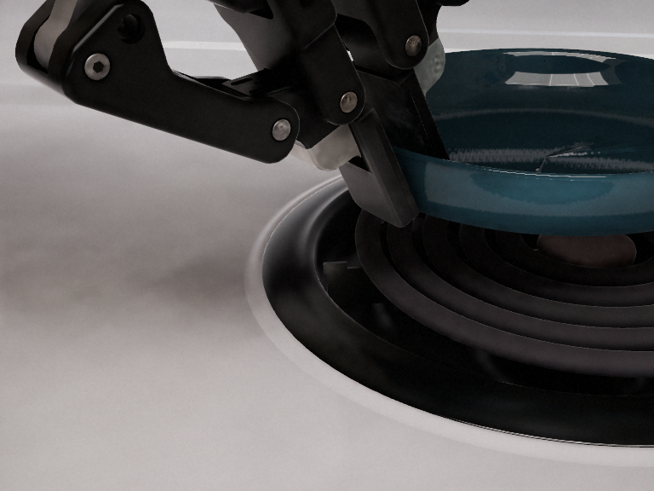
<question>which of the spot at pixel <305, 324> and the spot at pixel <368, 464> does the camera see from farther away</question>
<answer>The spot at pixel <305, 324> is further away.</answer>
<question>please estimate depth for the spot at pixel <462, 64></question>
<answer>Its depth is about 36.6 cm.</answer>
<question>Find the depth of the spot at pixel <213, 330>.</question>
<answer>30.3 cm or so.</answer>
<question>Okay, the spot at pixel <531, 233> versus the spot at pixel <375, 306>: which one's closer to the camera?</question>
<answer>The spot at pixel <531, 233>, I think.</answer>
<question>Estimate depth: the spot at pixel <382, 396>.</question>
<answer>About 27.0 cm from the camera.</answer>
